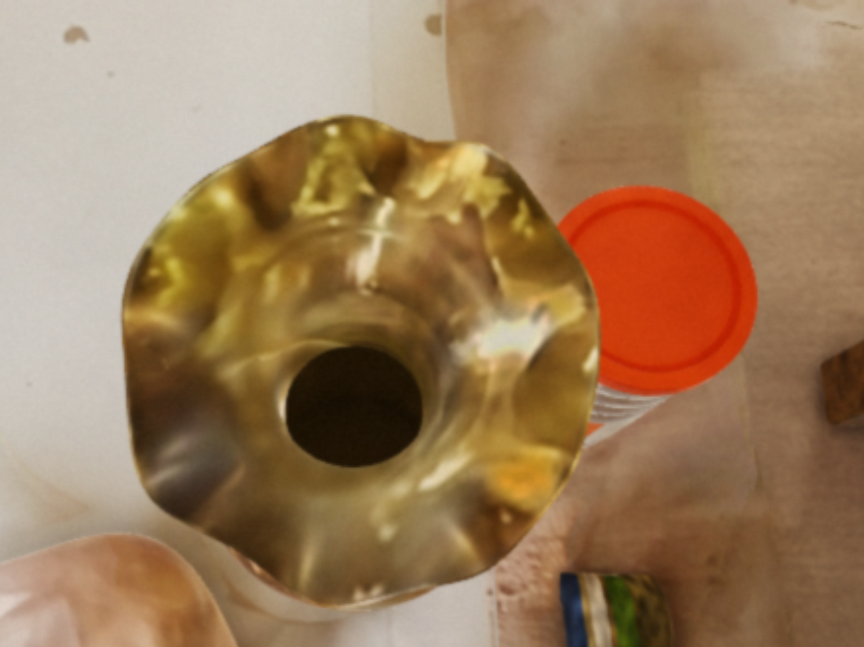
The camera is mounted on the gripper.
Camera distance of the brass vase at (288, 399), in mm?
Depth: 398 millimeters.

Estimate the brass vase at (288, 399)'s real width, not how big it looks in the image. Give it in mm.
110 millimeters or so.

